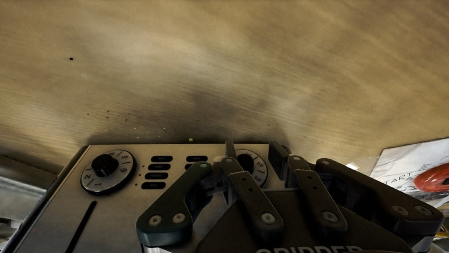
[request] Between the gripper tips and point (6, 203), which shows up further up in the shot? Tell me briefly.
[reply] The gripper tips are further up in the shot.
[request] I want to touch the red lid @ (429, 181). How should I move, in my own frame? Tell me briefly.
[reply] About 314 mm right, 97 mm down and 70 mm forward.
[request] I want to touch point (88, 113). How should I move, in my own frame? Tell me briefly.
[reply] About 174 mm left, 31 mm up and 32 mm forward.
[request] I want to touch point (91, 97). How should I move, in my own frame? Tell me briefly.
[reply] About 160 mm left, 49 mm up and 22 mm forward.
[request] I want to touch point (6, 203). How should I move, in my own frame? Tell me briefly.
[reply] About 314 mm left, 92 mm down and 40 mm forward.
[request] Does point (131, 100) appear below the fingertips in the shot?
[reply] No.
